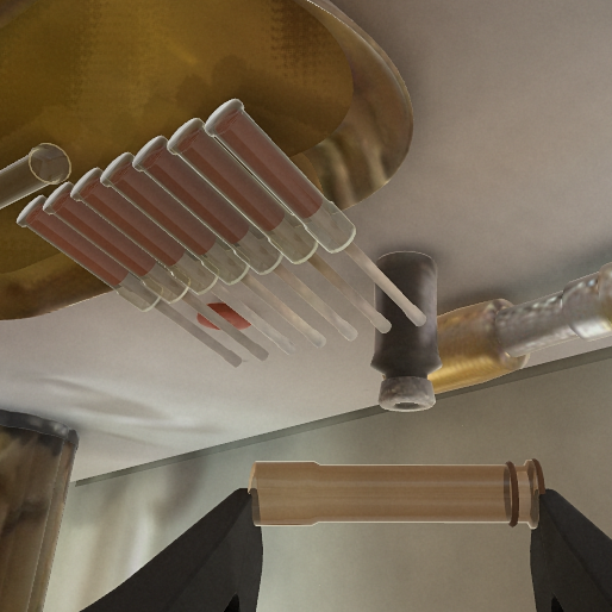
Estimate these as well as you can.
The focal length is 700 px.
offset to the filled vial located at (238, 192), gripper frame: Left by 1 inch, up by 1 inch and forward by 3 inches.
